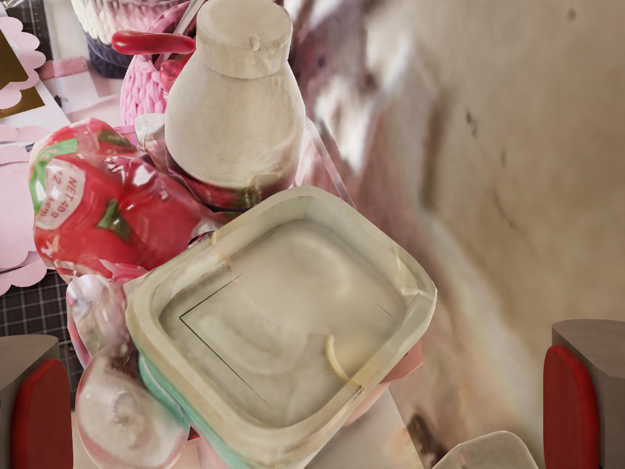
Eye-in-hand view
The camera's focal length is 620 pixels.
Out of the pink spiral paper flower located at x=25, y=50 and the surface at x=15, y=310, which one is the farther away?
The pink spiral paper flower located at x=25, y=50.

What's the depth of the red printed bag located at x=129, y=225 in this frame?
30 centimeters.

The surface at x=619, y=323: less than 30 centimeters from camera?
Yep.

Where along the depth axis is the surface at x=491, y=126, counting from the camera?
24 centimeters.

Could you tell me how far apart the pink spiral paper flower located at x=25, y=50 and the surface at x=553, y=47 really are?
44 centimeters.

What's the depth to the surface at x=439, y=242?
30 centimeters.

